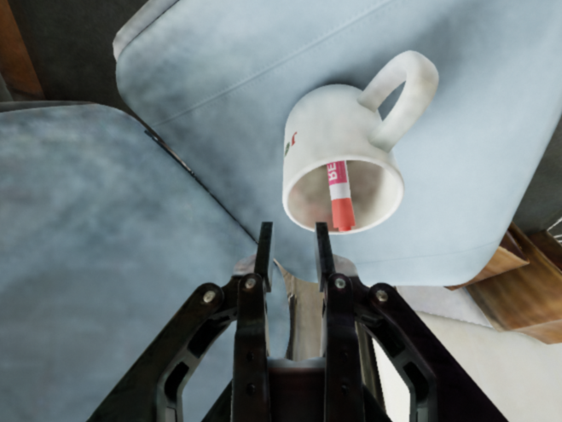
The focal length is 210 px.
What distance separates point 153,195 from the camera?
0.24 m

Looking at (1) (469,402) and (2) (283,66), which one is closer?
(1) (469,402)

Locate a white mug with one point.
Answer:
(330, 111)

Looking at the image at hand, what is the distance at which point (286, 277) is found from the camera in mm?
1616

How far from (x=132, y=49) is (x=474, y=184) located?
1.251ft

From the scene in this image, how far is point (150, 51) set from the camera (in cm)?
15.6

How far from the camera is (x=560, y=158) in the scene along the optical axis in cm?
80.3

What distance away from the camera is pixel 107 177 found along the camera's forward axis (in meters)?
0.20

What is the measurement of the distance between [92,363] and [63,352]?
0.091 ft

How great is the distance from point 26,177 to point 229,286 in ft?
0.54

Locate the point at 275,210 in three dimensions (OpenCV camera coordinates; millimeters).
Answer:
(-5, -3, 317)

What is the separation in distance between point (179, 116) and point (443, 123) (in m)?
0.27

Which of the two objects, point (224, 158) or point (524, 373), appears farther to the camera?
point (524, 373)

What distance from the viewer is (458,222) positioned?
290mm

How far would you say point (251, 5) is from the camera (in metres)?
0.12

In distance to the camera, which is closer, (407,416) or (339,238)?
(339,238)

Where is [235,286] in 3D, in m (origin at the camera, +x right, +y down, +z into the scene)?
(-0.022, 0.037, 0.108)

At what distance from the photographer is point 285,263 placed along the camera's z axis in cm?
44.0

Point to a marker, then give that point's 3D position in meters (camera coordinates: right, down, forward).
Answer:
(334, 176), at (0.047, -0.031, 0.171)
